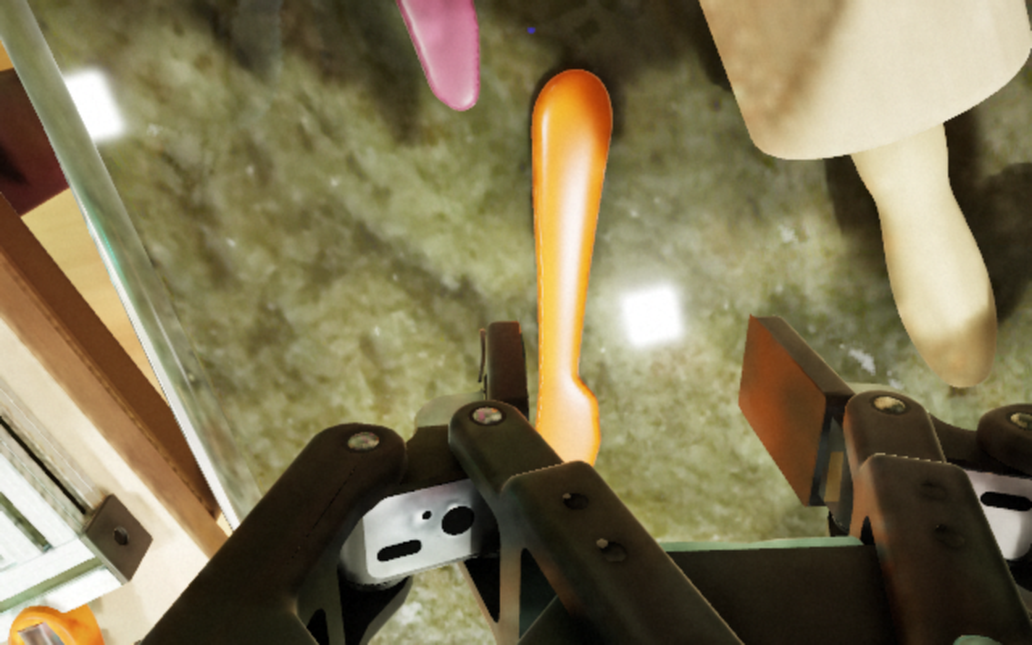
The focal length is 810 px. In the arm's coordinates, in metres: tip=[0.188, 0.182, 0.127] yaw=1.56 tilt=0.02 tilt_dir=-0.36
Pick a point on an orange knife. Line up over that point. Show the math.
Orange knife: pixel (568, 131)
Going straight down, the gripper lands at: (584, 246)
Gap right in the picture ≈ -0.006 m
Gap up in the picture ≈ 0.034 m
Picture right, in the arm's axes = (cos(yaw), sin(yaw)) = (cos(1.56), sin(1.56)) = (0.011, 1.000)
Picture up, in the arm's axes = (-sin(yaw), cos(yaw)) = (-1.000, 0.011)
Move = gap right * picture right + gap up * picture up = -0.006 * (0.011, 1.000) + 0.034 * (-1.000, 0.011) = (-0.034, -0.006) m
Goal = tip + move = (0.188, 0.182) + (-0.034, -0.006) = (0.154, 0.176) m
Length of the move = sqrt((-0.034)^2 + (-0.006)^2) = 0.035 m
Lined up before moving (within 0.02 m)? 0.035 >= 0.02, so no
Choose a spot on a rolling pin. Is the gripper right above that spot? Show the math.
Rolling pin: pixel (892, 94)
Going straight down, the gripper lands at: (584, 246)
Gap right in the picture ≈ 0.055 m
Gap up in the picture ≈ 0.052 m
Picture right, in the arm's axes = (cos(yaw), sin(yaw)) = (cos(1.56), sin(1.56)) = (0.011, 1.000)
Picture up, in the arm's axes = (-sin(yaw), cos(yaw)) = (-1.000, 0.011)
Move = gap right * picture right + gap up * picture up = 0.055 * (0.011, 1.000) + 0.052 * (-1.000, 0.011) = (-0.051, 0.056) m
Goal = tip + move = (0.188, 0.182) + (-0.051, 0.056) = (0.137, 0.238) m
Length of the move = sqrt((-0.051)^2 + 0.056^2) = 0.076 m
Lined up (within 0.02 m)? 0.076 >= 0.02, so no
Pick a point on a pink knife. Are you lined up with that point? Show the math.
Pink knife: pixel (431, 26)
Going straight down, the gripper lands at: (584, 246)
Gap right in the picture ≈ -0.043 m
Gap up in the picture ≈ 0.061 m
Picture right, in the arm's axes = (cos(yaw), sin(yaw)) = (cos(1.56), sin(1.56)) = (0.011, 1.000)
Picture up, in the arm's axes = (-sin(yaw), cos(yaw)) = (-1.000, 0.011)
Move = gap right * picture right + gap up * picture up = -0.043 * (0.011, 1.000) + 0.061 * (-1.000, 0.011) = (-0.061, -0.042) m
Goal = tip + move = (0.188, 0.182) + (-0.061, -0.042) = (0.127, 0.140) m
Length of the move = sqrt((-0.061)^2 + (-0.042)^2) = 0.074 m
Lined up (within 0.02 m)? 0.074 >= 0.02, so no
